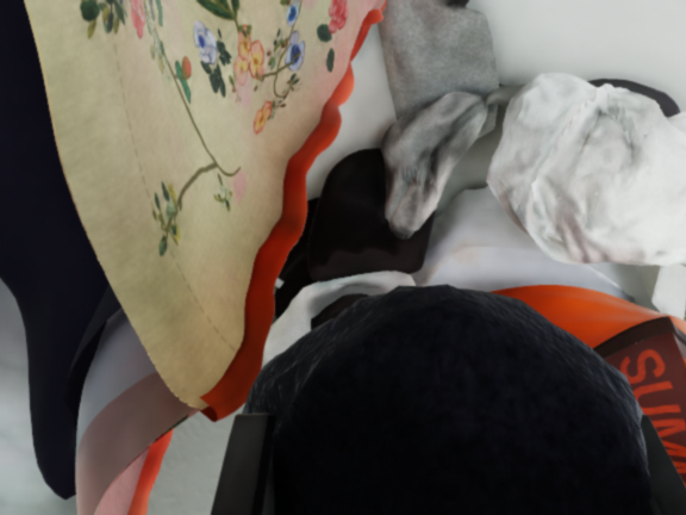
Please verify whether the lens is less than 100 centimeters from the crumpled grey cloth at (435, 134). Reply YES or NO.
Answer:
YES
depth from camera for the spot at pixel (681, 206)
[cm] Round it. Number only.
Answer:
43
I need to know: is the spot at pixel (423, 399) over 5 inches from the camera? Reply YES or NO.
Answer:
NO
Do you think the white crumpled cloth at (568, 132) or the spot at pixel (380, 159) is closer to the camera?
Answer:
white crumpled cloth at (568, 132)
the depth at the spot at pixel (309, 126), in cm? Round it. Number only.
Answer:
36
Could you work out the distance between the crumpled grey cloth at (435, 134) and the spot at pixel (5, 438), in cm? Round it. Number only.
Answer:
33
